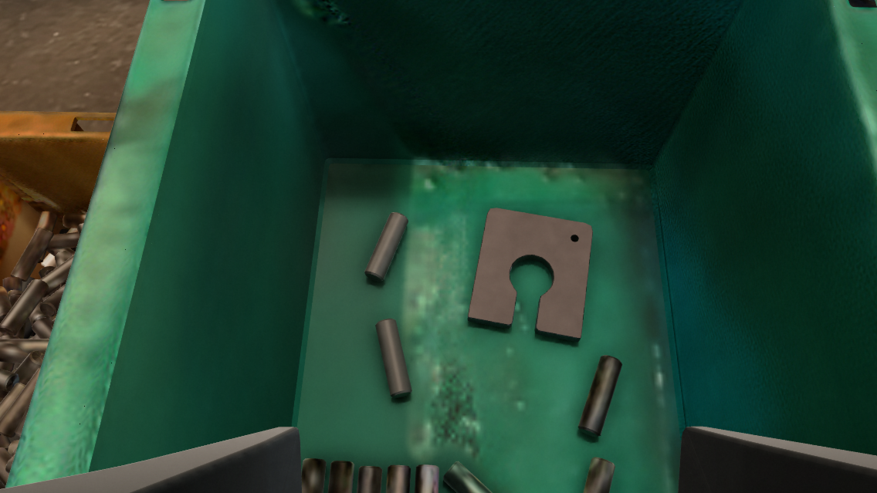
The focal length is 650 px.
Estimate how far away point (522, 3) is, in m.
0.238
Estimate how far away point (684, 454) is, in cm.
8.2
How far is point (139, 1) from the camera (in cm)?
62.3
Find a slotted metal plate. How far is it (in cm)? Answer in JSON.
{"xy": [559, 322], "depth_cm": 28.5}
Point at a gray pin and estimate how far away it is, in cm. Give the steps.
Position in the image: (395, 382)
Edges: (384, 319), (402, 396)
Apparent span = sqrt((402 - 384)**2 + (396 - 319)**2) = 79 px
Actual span ~ 3.4 cm
Distance from the camera = focal length * actual span / apparent span = 650 * 3.4 / 79 = 28.0 cm
